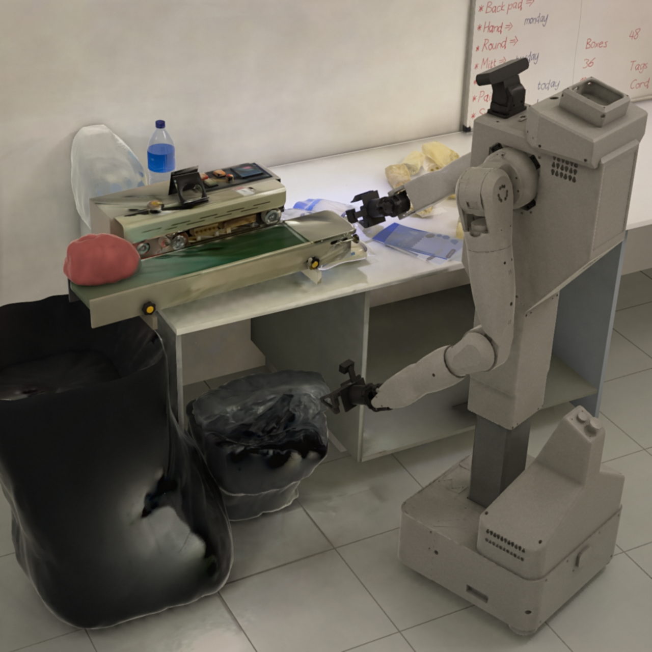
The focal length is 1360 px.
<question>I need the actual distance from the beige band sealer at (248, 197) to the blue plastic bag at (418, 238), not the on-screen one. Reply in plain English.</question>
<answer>They're about 0.63 meters apart.</answer>
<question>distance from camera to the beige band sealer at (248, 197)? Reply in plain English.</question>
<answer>Roughly 3.89 meters.</answer>
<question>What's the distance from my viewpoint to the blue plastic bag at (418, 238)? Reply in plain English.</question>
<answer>Roughly 4.25 meters.</answer>
